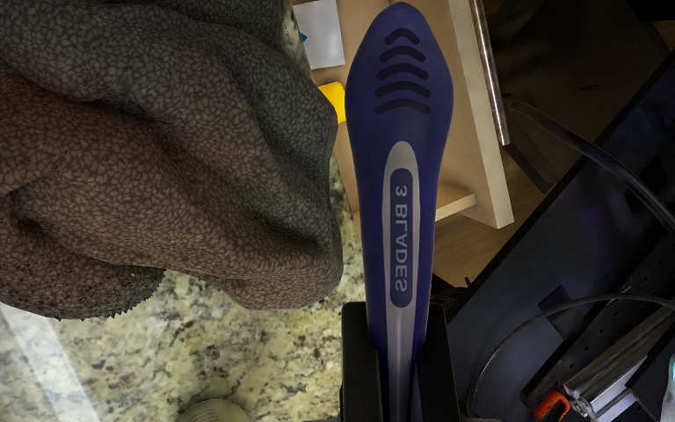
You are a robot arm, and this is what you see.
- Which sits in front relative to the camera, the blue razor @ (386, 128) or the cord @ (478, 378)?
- the blue razor
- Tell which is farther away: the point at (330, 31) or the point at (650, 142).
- the point at (650, 142)
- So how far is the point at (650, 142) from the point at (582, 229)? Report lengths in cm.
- 11.9 cm
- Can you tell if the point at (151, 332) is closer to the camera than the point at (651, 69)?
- yep
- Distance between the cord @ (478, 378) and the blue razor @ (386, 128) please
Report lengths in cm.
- 54.1 cm
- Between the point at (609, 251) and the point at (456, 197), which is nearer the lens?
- the point at (456, 197)
